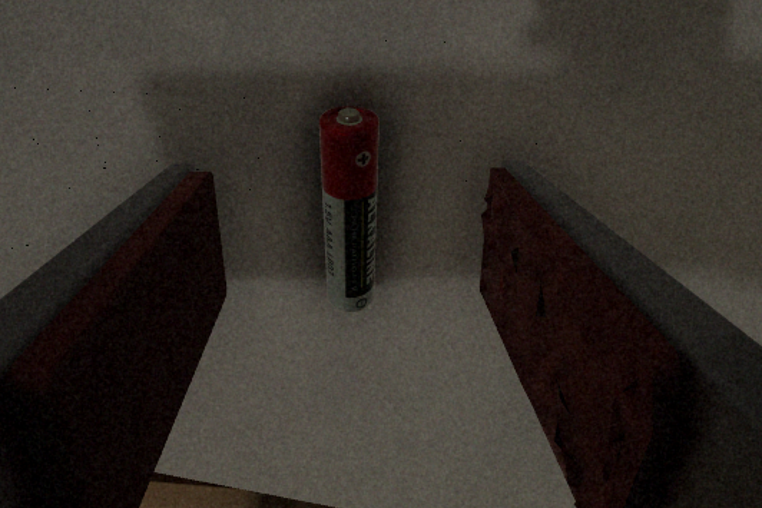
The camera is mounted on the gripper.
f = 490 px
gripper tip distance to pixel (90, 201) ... 55 millimetres
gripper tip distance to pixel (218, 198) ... 35 millimetres
